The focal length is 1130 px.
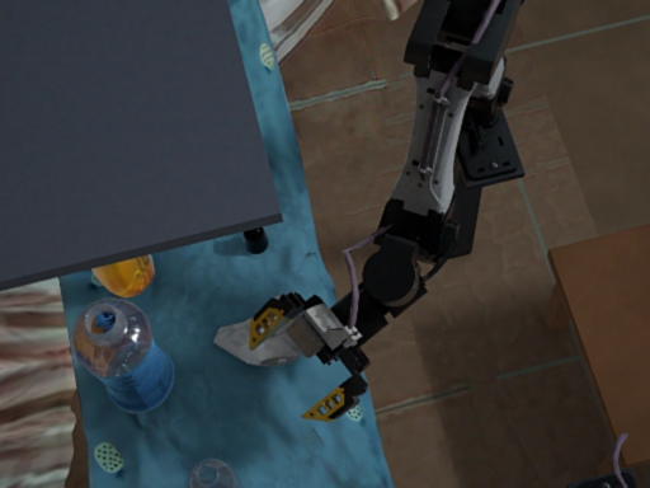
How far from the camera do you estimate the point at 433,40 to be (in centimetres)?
113.7

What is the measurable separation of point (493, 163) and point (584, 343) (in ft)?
1.04

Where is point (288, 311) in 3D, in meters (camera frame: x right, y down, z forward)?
(-0.041, 0.077, 1.276)

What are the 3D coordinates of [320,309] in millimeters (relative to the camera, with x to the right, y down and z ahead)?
(-5, 71, 1231)

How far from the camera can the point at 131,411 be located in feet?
4.60

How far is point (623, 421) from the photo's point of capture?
1.59 meters

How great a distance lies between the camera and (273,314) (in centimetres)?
131.2

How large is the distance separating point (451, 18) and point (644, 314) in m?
0.67

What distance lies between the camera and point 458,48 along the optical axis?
4.076ft

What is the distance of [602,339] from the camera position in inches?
64.37

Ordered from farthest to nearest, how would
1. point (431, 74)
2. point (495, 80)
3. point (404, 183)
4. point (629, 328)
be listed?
1. point (629, 328)
2. point (495, 80)
3. point (404, 183)
4. point (431, 74)

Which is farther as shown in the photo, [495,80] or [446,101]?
[495,80]

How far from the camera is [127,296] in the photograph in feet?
4.85

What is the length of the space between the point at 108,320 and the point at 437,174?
42.8cm

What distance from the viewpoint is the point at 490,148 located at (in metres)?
1.53

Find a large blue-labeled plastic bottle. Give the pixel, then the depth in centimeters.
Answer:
[140, 375], 130.8 centimeters

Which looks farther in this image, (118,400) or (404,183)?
(118,400)

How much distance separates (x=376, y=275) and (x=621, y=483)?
0.35m
